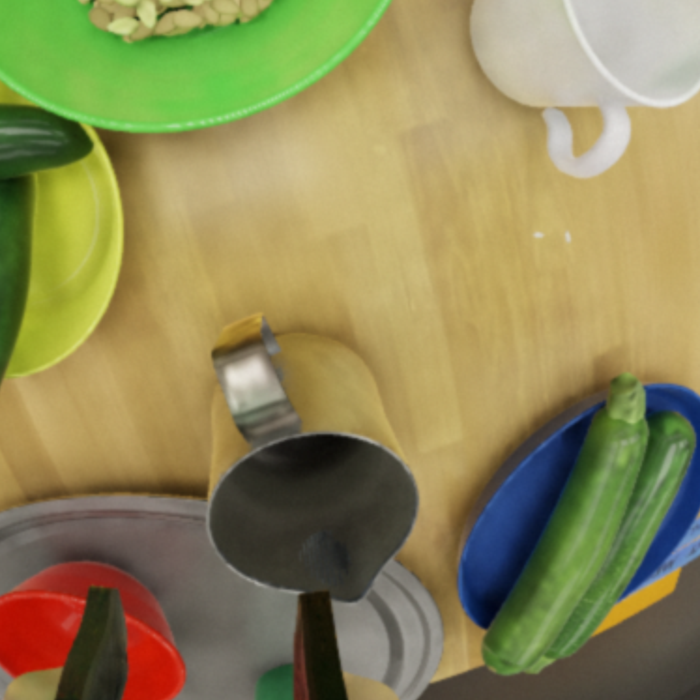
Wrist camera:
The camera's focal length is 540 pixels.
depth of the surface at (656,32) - 165 millimetres
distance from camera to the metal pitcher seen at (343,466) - 250 millimetres
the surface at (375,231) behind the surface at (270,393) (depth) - 74 millimetres
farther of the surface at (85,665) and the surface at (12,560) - the surface at (12,560)
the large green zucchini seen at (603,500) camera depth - 247 millimetres
